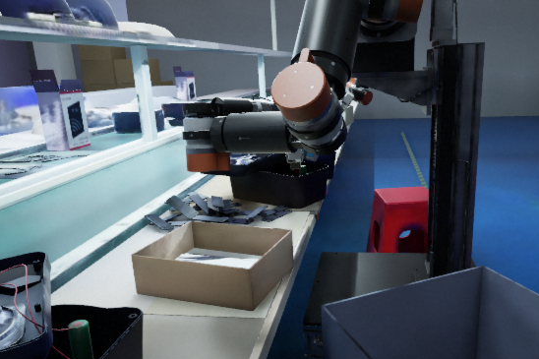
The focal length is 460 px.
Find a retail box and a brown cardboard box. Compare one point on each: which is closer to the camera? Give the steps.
Retail box: at (59, 122), depth ≈ 212.0 cm
Brown cardboard box: at (196, 277), depth ≈ 68.3 cm
Depths: 68.3 < 212.0
Answer: brown cardboard box
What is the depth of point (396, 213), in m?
2.161
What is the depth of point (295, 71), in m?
0.717
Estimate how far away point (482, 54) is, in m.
1.262
